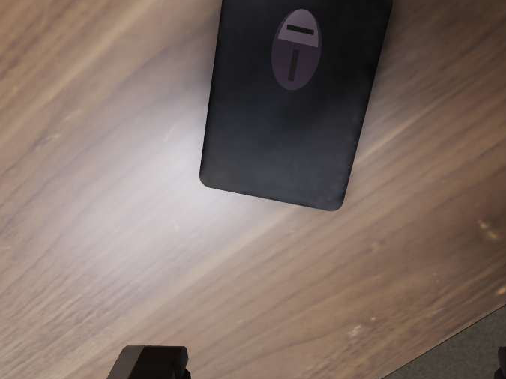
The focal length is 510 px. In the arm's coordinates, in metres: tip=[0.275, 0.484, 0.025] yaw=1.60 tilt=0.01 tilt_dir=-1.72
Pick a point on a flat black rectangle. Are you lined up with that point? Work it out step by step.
Flat black rectangle: at (269, 49)
Spot straight below the gripper: (335, 195)
Error right in the picture ≈ -0.028 m
Error up in the picture ≈ 0.065 m
Picture right, in the arm's axes = (cos(yaw), sin(yaw)) = (cos(1.60), sin(1.60)) = (-0.029, 1.000)
Picture up, in the arm's axes = (-sin(yaw), cos(yaw)) = (-1.000, -0.029)
Move = error right * picture right + error up * picture up = -0.028 * (-0.029, 1.000) + 0.065 * (-1.000, -0.029) = (-0.064, -0.030) m
Target = tip + move = (0.275, 0.484) + (-0.064, -0.030) = (0.211, 0.454) m
Distance to move = sqrt((-0.064)^2 + (-0.030)^2) = 0.071 m
Lined up (within 0.02 m)? 0.071 >= 0.02, so no
